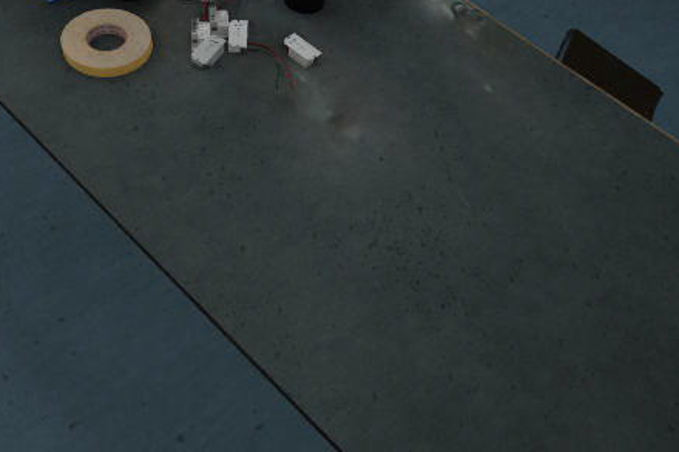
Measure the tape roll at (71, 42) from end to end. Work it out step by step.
Real size: about 19.7 cm
Endpoints: (60, 43), (152, 43)
Size in the image = 152 - 60 = 92 px
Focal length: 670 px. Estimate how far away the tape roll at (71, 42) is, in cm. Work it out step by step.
Distance = focal length * real size / size in the image = 670 * 19.7 / 92 = 143.5 cm
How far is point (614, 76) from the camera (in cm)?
206.1
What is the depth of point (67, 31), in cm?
148.6
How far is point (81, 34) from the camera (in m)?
1.485
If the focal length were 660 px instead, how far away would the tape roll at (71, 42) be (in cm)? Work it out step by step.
Distance = focal length * real size / size in the image = 660 * 19.7 / 92 = 141.3 cm
